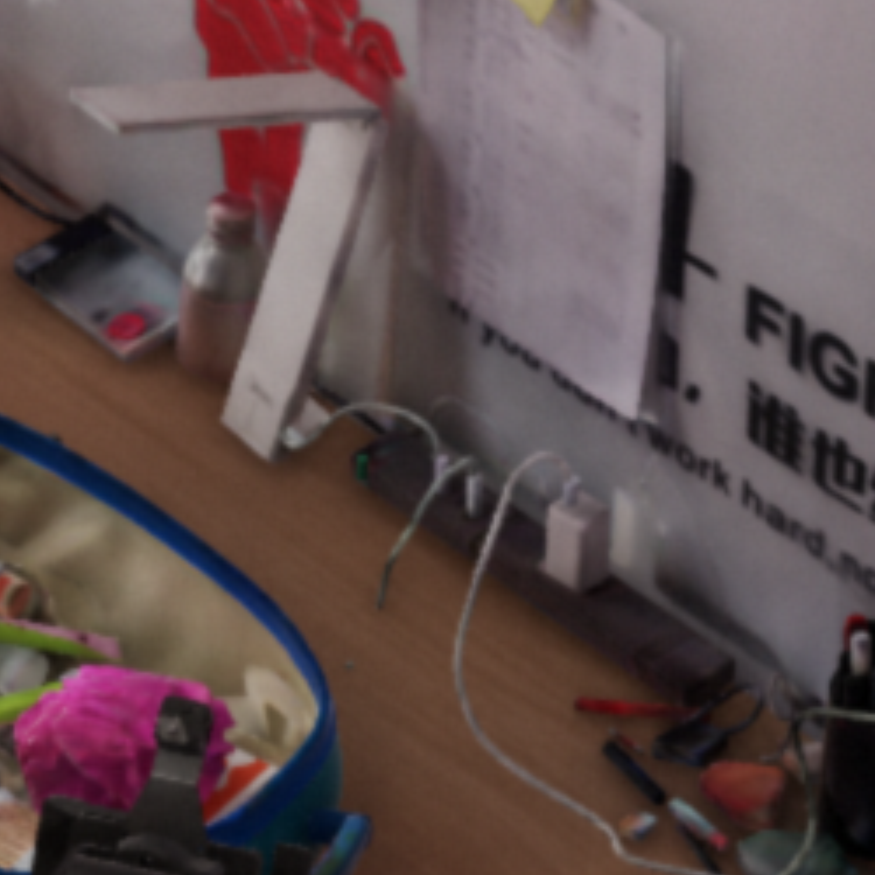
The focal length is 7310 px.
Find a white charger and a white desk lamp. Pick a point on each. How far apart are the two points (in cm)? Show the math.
White charger: pixel (586, 516), depth ≈ 441.7 cm
White desk lamp: pixel (288, 285), depth ≈ 453.3 cm
Offset across the image ≈ 22.0 cm
Depth offset = 453.3 − 441.7 = 11.6 cm
Total distance = √(offset across the image² + depth offset²) = √(22.0² + 11.6²) = 24.9 cm
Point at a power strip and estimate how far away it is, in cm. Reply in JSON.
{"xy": [645, 645], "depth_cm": 441.2}
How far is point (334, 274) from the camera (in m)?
4.503
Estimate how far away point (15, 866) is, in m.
4.189
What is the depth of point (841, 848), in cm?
429.6
